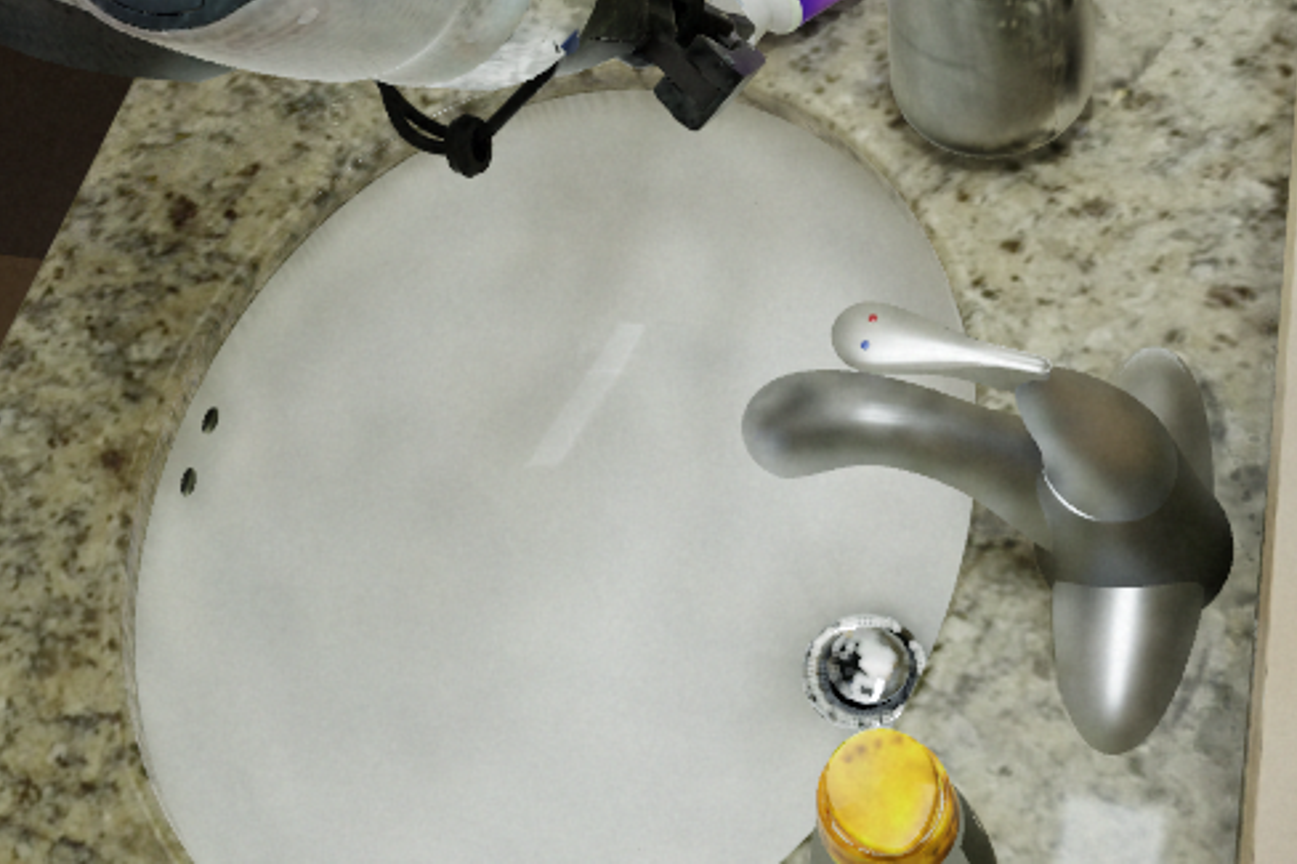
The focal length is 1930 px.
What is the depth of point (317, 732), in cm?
85.3
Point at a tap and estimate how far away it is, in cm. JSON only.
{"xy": [1096, 519], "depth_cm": 66.2}
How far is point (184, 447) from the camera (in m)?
0.86
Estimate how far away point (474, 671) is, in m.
0.89
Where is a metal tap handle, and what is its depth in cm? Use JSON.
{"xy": [862, 349], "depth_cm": 64.2}
